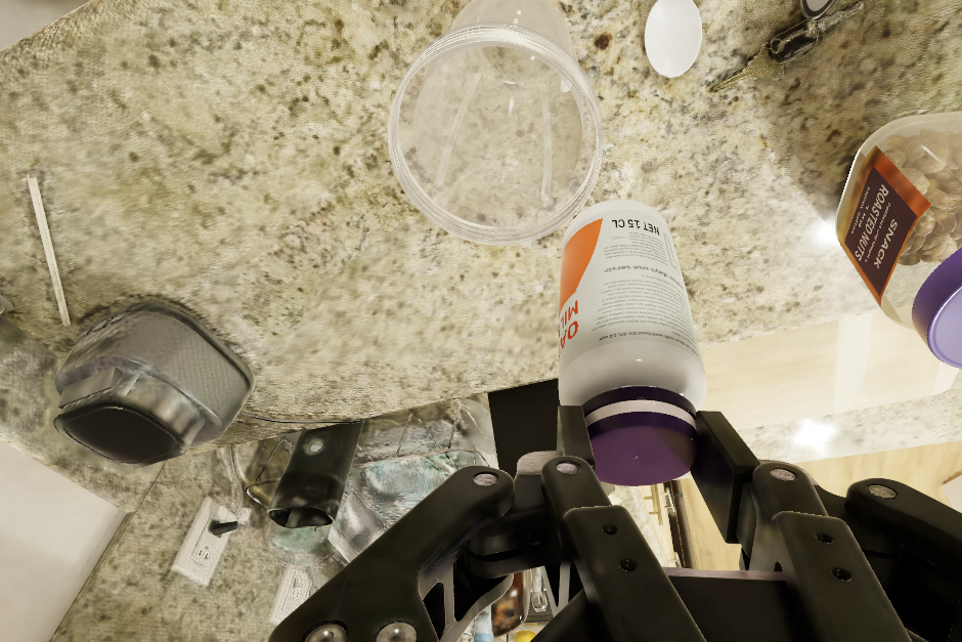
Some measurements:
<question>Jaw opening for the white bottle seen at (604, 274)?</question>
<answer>4.6 centimeters</answer>
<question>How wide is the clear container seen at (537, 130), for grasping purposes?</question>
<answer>10.3 centimeters</answer>
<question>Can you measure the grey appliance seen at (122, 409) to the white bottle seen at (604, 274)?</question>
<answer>56.4 centimeters</answer>
